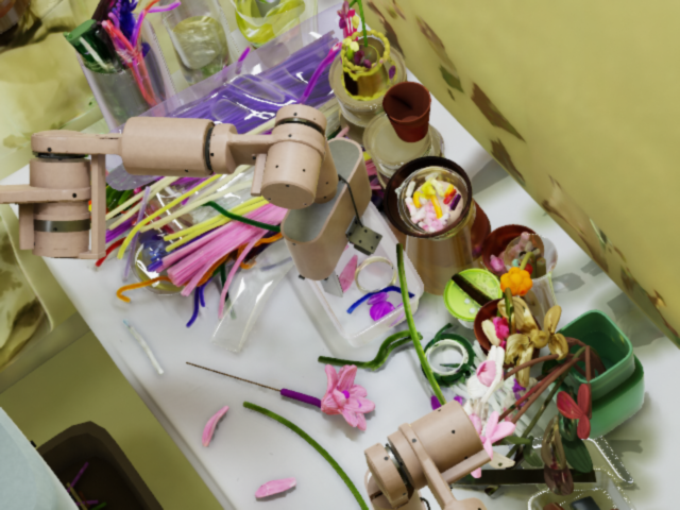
In camera coordinates, the pink flower near (340, 383) has a depth of 2.12m.
Along the camera's viewing axis, the empty clear bag near (239, 303) is 2.22m out.
Along the camera's viewing axis, the bent green pipe cleaner near (373, 363) is 2.16m out.
Between the point at (352, 146) and the point at (4, 357), the more distant from the lens is the point at (4, 357).
By my estimate, the point at (477, 222) is 2.13m from the camera.
The range from the camera to the point at (376, 310) is 2.18m.
Relative to the camera, the point at (33, 474) sits at a depth of 1.54m.
The point at (441, 188) lies at roughly 2.05m from the camera.
